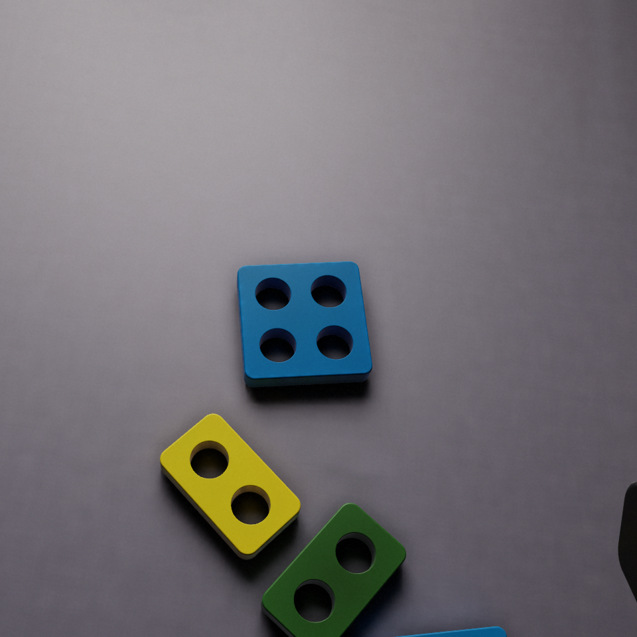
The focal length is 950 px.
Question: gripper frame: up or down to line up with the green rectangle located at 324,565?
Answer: Down

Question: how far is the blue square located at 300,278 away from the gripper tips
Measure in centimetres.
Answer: About 23.8 centimetres

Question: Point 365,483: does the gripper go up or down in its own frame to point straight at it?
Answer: Down

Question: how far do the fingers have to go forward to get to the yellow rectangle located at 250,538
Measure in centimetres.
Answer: About 17.3 centimetres

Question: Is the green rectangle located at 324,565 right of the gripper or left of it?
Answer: Right

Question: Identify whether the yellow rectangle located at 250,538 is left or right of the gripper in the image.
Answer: Right

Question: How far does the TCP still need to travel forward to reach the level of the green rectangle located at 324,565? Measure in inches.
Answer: About 6.6 inches

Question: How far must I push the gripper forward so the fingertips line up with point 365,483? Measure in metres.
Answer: About 0.192 metres

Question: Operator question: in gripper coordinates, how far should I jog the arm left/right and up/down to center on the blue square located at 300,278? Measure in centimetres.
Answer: Right by 3.4 centimetres; down by 2.9 centimetres

